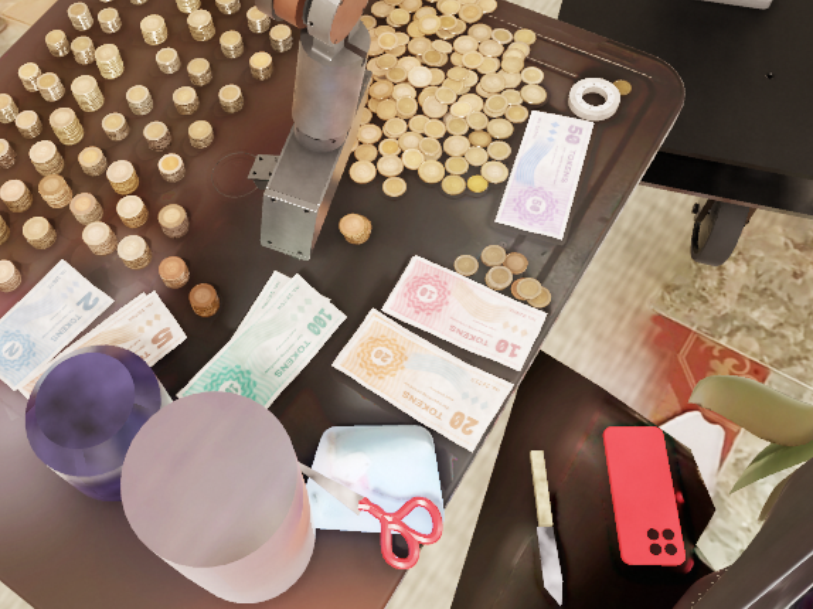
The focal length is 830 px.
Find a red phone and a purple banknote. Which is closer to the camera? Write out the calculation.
Red phone: at (663, 540), depth: about 97.4 cm
Purple banknote: at (536, 189), depth: about 82.8 cm
Depths: 82.8 < 97.4
Answer: purple banknote
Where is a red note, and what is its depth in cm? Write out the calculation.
Position in the image: (448, 302)
Opposite edges: (399, 283), (533, 343)
Apparent span = sqrt((533 - 399)^2 + (343 - 283)^2) = 147 px
Real span: about 13.5 cm
Depth = focal length * real span / apparent span = 830 * 13.5 / 147 = 76.2 cm
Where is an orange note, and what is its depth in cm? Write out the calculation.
Position in the image: (376, 359)
Opposite edges: (357, 338), (492, 418)
Apparent span = sqrt((492 - 357)^2 + (418 - 338)^2) = 157 px
Real span: about 14.1 cm
Depth = focal length * real span / apparent span = 830 * 14.1 / 157 = 74.5 cm
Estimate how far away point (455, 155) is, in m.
0.853
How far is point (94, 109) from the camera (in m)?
0.939
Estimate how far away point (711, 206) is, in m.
1.449
